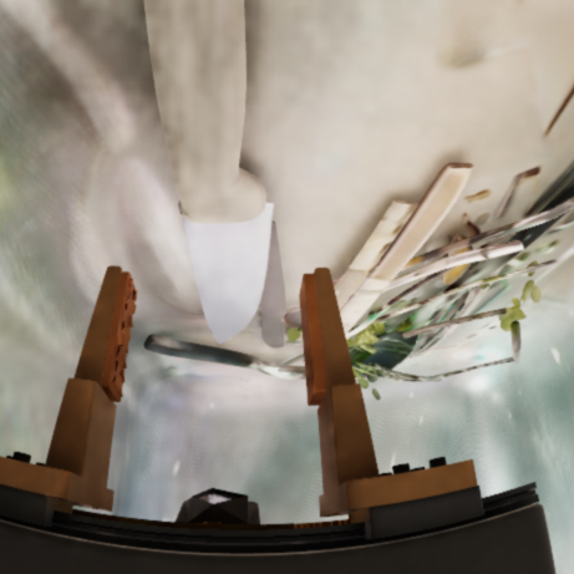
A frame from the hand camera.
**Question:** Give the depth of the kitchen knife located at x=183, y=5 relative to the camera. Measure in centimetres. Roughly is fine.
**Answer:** 8 centimetres

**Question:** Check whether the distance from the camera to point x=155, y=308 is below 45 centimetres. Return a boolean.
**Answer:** True

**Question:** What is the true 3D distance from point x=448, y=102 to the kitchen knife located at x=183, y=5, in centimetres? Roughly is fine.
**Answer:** 10 centimetres

